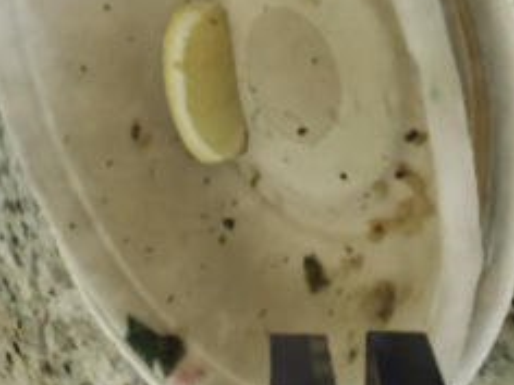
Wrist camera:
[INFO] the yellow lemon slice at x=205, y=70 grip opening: 2.4 cm.
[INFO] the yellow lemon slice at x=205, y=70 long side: 5.3 cm.
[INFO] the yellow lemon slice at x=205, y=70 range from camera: 23.3 cm.
